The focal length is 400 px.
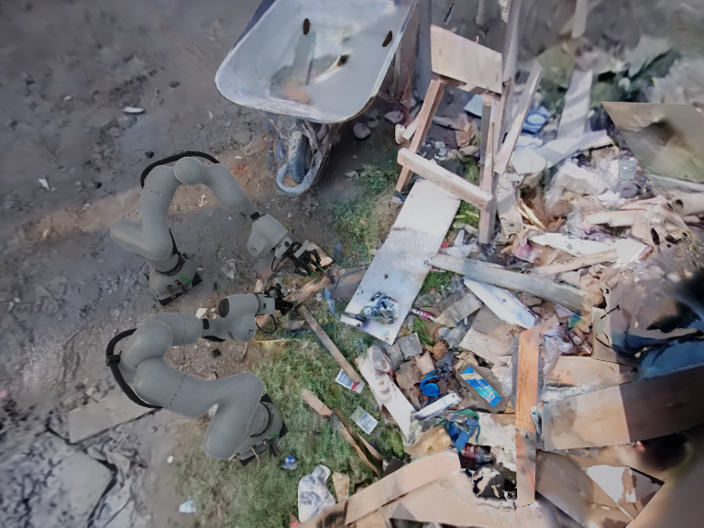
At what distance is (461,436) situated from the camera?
4.268ft

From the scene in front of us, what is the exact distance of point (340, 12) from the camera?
1.879 m

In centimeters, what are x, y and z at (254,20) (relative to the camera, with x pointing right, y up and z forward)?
(-42.2, 105.2, 174.3)

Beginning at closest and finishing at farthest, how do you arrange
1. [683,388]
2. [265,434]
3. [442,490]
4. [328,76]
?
[683,388]
[442,490]
[265,434]
[328,76]

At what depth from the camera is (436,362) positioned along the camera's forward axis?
1.514m

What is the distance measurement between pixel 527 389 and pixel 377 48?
1562 mm

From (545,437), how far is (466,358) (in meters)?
0.380

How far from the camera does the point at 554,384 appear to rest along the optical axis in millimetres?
1207

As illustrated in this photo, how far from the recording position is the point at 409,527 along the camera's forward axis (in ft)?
4.075

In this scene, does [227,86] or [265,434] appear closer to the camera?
[265,434]

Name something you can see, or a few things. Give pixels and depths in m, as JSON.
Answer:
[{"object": "wheelbarrow", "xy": [300, 57], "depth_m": 1.883}, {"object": "long tan plank", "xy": [353, 504], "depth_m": 1.300}, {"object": "orange plank", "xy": [523, 423], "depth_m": 1.189}, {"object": "white painted board", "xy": [390, 269], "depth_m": 1.725}, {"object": "wide board", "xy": [609, 420], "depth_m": 1.091}]

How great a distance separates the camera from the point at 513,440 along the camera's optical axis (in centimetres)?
126.9

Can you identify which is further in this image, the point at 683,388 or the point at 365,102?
the point at 365,102

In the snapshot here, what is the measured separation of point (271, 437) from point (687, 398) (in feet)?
4.199

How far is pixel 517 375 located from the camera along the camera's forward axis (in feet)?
3.991

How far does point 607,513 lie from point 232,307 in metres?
1.250

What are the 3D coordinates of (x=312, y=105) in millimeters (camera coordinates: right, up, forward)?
(-172, 684, 1744)

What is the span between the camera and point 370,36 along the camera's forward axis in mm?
1882
